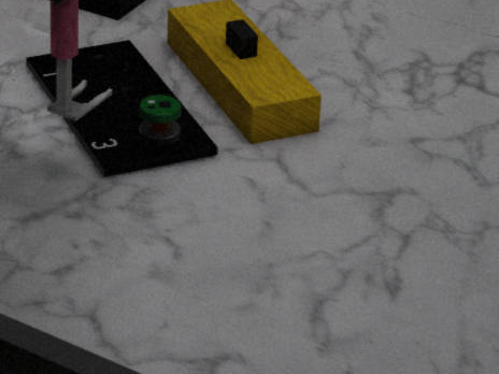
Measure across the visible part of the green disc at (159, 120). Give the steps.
Actual size ≈ 4.0 cm
Opposite edges: (159, 94), (159, 145)
Size in pixels = 145 - 94 = 51 px
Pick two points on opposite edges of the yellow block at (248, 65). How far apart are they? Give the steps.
Actual size ≈ 6.7 cm
Opposite edges: (211, 96), (274, 45)
Size in pixels = √((274 - 211)² + (96 - 45)²) = 81 px
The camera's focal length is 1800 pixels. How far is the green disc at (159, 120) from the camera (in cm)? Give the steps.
Distance = focal length × actual size / size in pixels = 1800 × 4.0 / 51 = 141.2 cm
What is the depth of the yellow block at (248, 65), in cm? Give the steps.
Distance = focal length × actual size / size in pixels = 1800 × 6.7 / 81 = 148.9 cm
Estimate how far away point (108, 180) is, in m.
1.337
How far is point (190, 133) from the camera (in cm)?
138.0
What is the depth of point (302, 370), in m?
1.137
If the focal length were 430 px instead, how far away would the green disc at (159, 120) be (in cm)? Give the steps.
Distance = focal length × actual size / size in pixels = 430 × 4.0 / 51 = 33.7 cm
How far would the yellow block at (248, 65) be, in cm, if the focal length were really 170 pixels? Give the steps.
Distance = focal length × actual size / size in pixels = 170 × 6.7 / 81 = 14.1 cm
